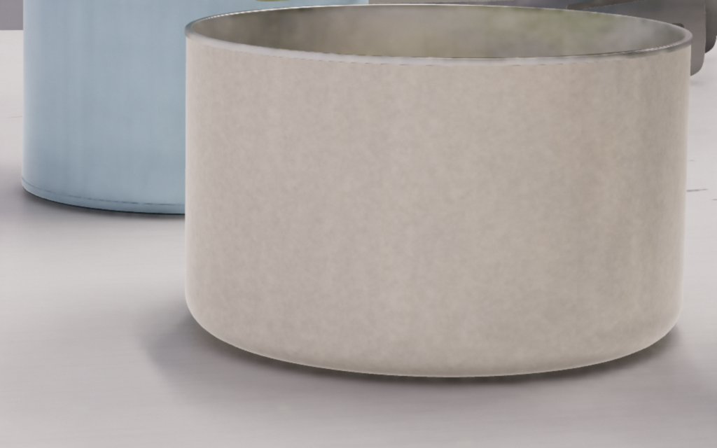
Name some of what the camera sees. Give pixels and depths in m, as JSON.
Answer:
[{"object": "beige round bowl", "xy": [495, 161], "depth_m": 0.482}]

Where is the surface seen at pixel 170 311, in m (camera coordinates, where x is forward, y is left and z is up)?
(0.554, 0.044, -0.021)

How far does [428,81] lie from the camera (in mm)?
478

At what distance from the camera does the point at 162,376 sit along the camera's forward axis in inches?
19.48

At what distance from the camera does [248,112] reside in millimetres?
496

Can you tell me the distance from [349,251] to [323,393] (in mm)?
30

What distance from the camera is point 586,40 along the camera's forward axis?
1.881 feet

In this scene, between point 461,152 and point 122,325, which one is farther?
point 122,325

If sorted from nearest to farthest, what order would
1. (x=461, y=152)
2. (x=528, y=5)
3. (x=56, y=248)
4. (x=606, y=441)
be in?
(x=606, y=441) → (x=461, y=152) → (x=56, y=248) → (x=528, y=5)

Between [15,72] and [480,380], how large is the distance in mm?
528

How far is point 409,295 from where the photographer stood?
1.595ft

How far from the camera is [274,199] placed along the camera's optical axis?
1.623 ft

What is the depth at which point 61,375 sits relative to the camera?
0.494 m

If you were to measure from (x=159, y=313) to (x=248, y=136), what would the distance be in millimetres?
71

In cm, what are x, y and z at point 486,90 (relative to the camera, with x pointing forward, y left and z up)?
(47.9, -2.6, 2.7)

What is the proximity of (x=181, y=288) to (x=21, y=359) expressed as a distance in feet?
0.255

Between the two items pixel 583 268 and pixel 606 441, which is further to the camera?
pixel 583 268

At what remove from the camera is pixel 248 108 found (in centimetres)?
49.6
